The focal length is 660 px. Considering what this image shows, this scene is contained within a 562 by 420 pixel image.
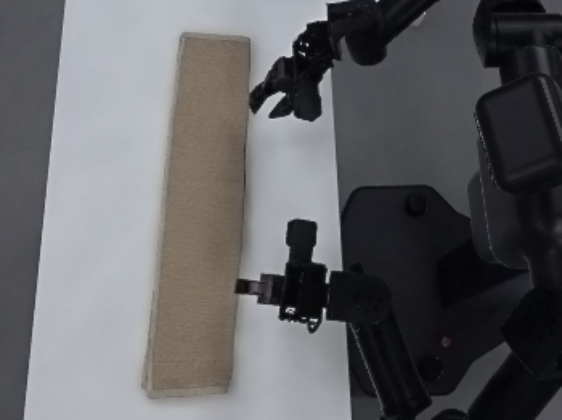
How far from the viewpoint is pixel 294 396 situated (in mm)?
1362

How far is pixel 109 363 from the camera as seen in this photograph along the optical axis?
1.35 m

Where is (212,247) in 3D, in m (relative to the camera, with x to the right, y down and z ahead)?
(-0.136, 0.075, 1.419)

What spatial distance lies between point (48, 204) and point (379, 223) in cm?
93.0

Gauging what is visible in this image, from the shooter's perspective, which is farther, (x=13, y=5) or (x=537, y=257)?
(x=13, y=5)

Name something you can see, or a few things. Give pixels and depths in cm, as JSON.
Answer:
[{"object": "long brown towel strip", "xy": [220, 121], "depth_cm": 150.4}]

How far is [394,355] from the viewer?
1070 mm

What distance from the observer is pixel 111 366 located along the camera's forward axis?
1.35m

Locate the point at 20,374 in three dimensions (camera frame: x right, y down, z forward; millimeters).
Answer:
(-746, 472, 2100)

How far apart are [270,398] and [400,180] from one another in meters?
1.19

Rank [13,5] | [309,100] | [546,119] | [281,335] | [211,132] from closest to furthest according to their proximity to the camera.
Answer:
[546,119]
[309,100]
[281,335]
[211,132]
[13,5]

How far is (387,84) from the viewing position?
2.46m

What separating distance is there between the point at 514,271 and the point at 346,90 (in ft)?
3.95

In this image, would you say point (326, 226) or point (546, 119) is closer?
point (546, 119)

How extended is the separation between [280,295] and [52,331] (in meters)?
0.47

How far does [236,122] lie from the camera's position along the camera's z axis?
4.936 feet

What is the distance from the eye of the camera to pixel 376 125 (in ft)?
7.89

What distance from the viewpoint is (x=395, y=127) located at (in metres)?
2.41
